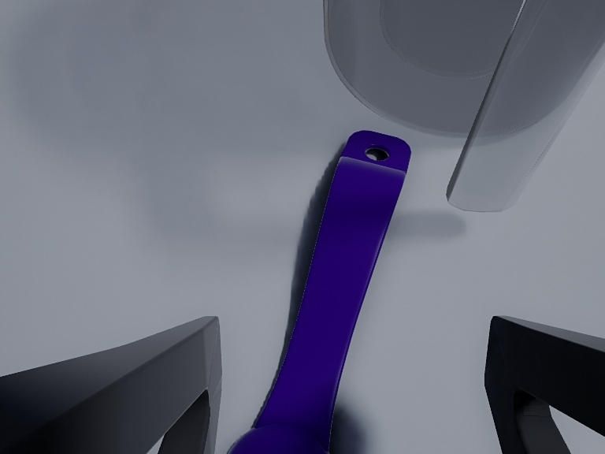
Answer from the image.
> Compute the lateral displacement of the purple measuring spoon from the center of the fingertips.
Left: 0.9 cm
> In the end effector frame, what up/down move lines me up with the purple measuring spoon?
Down: 2.8 cm
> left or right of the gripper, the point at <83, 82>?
Left
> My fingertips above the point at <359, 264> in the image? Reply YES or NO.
NO
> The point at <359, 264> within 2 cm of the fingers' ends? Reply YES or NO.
NO
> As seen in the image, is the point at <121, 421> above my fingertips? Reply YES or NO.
NO
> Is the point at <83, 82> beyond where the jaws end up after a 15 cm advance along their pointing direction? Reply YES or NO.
NO
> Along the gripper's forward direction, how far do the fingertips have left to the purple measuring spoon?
Approx. 1.8 cm
